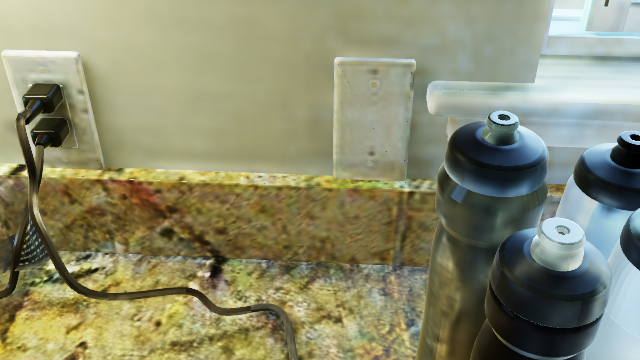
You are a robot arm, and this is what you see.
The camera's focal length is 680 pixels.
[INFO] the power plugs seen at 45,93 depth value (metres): 0.60
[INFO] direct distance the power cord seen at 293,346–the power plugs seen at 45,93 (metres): 0.31
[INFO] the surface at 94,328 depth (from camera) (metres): 0.64
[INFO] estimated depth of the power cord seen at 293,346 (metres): 0.61
